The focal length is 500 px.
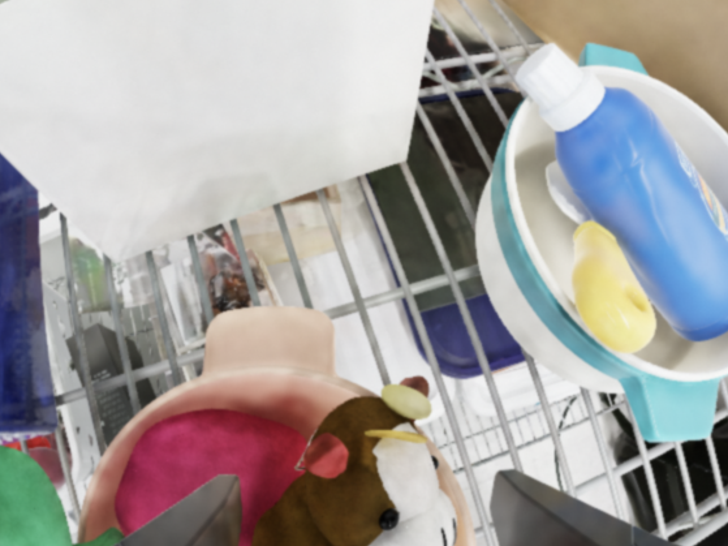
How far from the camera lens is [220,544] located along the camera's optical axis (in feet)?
0.236

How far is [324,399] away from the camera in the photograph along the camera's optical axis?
0.158 metres

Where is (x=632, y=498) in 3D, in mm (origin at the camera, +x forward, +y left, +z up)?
(818, -542, -420)

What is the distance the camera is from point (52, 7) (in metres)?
0.083

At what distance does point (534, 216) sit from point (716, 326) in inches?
3.60

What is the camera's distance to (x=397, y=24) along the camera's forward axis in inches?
5.65

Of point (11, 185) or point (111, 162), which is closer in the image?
point (111, 162)

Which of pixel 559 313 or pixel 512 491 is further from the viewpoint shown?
pixel 559 313

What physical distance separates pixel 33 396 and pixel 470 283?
19.60 inches

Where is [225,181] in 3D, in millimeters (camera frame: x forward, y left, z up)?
(179, 50, 35)

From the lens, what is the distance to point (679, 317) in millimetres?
164

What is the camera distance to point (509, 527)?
8.4 centimetres

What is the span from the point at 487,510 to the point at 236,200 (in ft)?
2.783

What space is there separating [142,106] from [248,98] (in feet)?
0.105

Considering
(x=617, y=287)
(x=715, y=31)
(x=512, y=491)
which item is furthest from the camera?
(x=715, y=31)

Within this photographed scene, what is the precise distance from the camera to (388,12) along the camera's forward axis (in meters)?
0.137

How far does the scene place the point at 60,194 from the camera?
144mm
